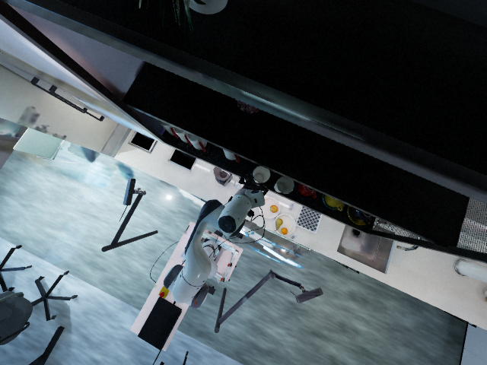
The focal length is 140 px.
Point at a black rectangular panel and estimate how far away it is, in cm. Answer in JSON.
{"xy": [163, 309], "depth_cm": 126.7}
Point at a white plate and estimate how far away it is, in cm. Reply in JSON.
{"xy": [286, 218], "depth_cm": 142.6}
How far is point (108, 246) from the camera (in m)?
0.885
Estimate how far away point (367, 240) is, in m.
1.545
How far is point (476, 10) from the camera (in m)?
0.246
